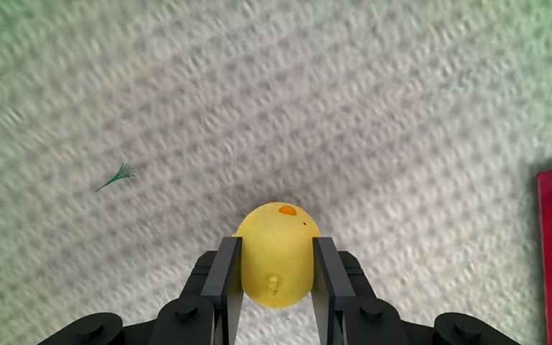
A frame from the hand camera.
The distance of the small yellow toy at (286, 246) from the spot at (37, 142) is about 11 centimeters.
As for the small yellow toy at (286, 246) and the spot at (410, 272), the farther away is the spot at (410, 272).
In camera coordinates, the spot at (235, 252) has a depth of 10 centimeters.
